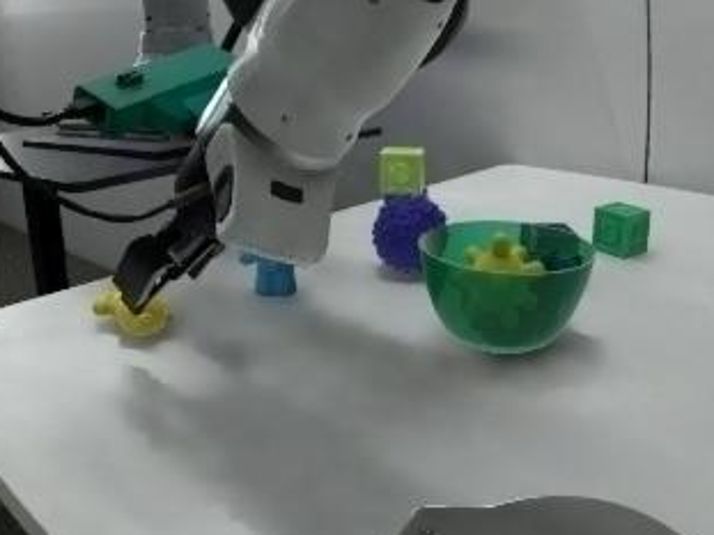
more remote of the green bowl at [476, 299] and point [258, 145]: The green bowl at [476, 299]
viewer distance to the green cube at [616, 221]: 78.2 centimeters
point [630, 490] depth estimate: 36.6 centimeters
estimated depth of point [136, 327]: 54.7 centimeters
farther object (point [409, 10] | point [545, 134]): Point [545, 134]
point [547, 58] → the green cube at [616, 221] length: 62.9 centimeters
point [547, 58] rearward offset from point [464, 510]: 96.6 centimeters
